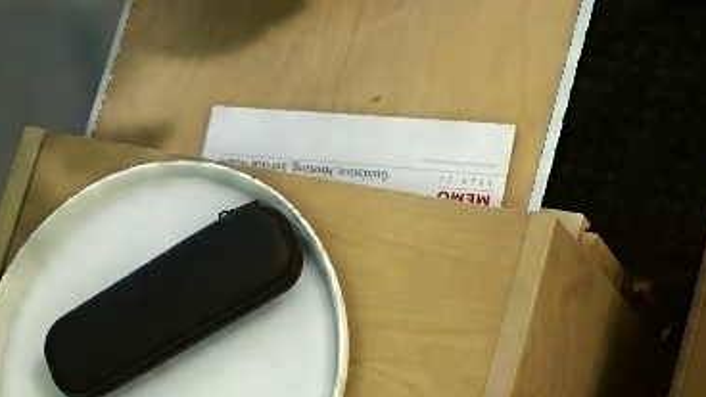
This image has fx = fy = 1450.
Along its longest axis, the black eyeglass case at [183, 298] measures 0.182 metres.
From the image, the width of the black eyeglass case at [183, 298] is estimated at 0.060 metres.
